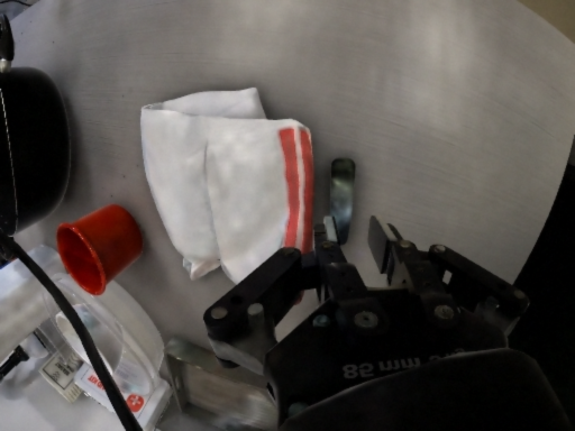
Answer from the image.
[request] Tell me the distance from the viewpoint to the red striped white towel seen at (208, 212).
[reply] about 228 mm
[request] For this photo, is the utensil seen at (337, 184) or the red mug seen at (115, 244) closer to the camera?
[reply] the utensil
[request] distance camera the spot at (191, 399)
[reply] about 435 mm
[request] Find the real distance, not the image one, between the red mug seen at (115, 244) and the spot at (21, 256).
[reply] about 183 mm
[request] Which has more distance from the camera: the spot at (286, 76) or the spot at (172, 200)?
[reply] the spot at (172, 200)
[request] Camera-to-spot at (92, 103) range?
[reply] about 233 mm
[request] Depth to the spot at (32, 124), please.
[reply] about 180 mm
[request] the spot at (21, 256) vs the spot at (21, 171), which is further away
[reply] the spot at (21, 171)
